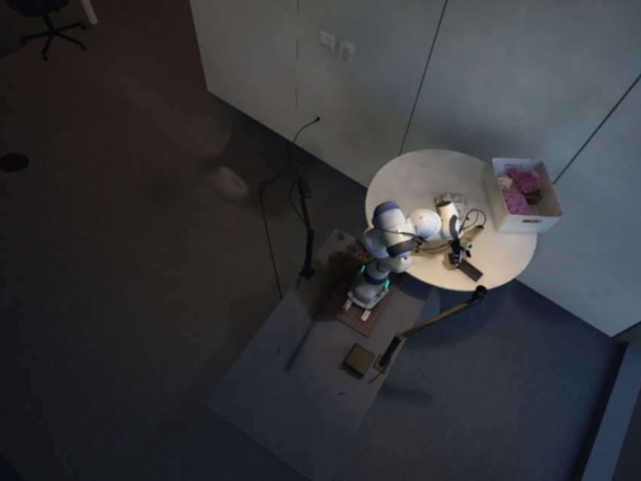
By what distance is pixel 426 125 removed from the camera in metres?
2.841

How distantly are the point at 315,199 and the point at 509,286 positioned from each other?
1.697 metres

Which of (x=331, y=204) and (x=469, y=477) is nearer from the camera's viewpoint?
(x=469, y=477)

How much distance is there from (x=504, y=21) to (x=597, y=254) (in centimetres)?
156.8

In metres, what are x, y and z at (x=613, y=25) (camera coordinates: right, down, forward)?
(1.278, -0.936, 1.833)

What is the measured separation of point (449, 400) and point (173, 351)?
186.2 cm

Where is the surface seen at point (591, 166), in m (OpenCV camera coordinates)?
(1.493, -0.409, 2.323)

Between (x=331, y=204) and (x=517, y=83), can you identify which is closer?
(x=517, y=83)

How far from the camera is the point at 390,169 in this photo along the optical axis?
2394 millimetres

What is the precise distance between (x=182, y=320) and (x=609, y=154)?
2.793 metres

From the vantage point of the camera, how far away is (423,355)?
2.960m

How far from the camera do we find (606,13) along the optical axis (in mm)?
1820

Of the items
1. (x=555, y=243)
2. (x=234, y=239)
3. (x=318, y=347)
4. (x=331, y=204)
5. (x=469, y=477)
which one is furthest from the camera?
(x=331, y=204)

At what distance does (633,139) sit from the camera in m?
2.091

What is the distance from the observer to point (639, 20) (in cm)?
176.4

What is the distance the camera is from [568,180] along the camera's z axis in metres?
2.466

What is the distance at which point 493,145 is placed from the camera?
2623mm
